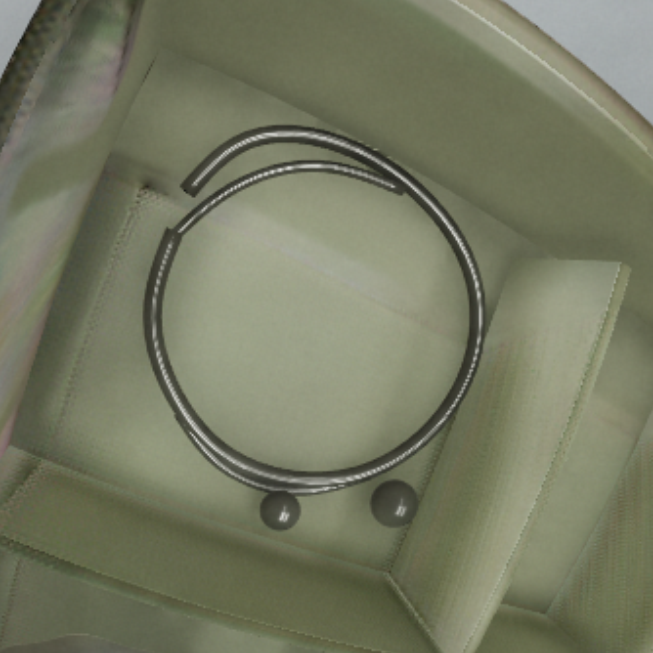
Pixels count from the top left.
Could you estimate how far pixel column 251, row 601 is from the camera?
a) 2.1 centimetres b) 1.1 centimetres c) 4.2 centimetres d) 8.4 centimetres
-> d
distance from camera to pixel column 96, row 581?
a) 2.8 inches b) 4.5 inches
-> a
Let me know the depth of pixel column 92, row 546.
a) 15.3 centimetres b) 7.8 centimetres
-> b
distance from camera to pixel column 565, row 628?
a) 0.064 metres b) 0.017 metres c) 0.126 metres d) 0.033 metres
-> c
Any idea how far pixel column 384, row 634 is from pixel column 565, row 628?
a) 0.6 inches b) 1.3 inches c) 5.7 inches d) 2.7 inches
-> d
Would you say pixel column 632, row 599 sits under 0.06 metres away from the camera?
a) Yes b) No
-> b
